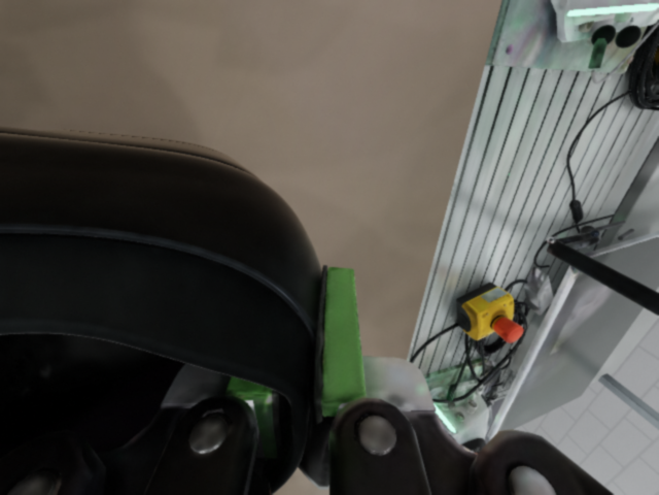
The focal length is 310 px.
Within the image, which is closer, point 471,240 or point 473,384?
point 471,240

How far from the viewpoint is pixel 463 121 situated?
8.95 inches

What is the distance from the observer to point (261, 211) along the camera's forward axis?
73mm

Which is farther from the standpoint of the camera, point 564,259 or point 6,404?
point 564,259

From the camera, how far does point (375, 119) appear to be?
20.3 centimetres

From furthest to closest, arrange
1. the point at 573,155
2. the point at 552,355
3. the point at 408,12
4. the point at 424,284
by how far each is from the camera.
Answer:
1. the point at 552,355
2. the point at 573,155
3. the point at 424,284
4. the point at 408,12

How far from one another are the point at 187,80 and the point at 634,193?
0.87 metres

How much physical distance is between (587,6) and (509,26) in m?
0.07

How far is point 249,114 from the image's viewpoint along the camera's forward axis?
0.578ft

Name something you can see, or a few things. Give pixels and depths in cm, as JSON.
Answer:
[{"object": "emergency stop button", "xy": [478, 306], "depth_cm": 53.9}]

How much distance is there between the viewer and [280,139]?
18.9 centimetres

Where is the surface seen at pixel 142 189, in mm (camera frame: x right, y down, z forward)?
(-37, -12, 62)

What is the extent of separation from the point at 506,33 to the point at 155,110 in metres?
0.37

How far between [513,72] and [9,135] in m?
0.47

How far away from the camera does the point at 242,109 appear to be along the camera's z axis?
0.17 meters

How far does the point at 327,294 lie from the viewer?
2.80 inches

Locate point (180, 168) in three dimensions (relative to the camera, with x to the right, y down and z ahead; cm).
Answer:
(-3.5, -1.8, 7.3)

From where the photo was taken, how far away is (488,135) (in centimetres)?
41.3
